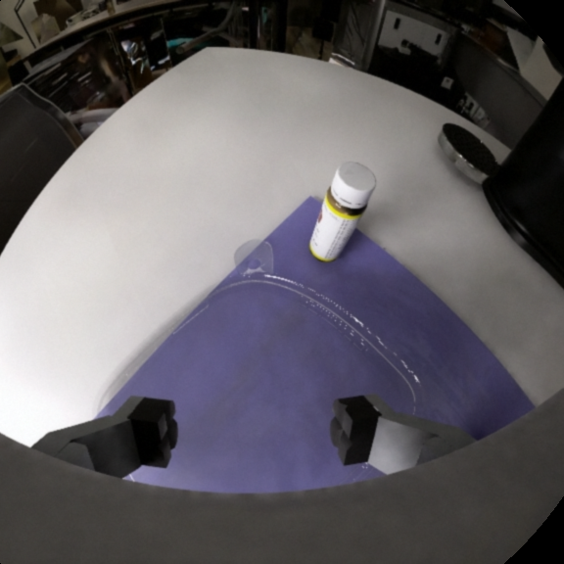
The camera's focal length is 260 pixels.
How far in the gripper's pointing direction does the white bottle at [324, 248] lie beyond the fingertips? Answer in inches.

3.4 in

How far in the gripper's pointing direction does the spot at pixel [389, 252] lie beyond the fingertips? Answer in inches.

4.3 in

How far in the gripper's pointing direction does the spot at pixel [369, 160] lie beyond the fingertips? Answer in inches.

6.0 in

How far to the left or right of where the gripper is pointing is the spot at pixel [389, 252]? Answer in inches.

right: 4.4 in

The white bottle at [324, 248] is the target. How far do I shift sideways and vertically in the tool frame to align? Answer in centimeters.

right: 4.8 cm, up: 6.5 cm

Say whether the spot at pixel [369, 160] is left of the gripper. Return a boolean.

false

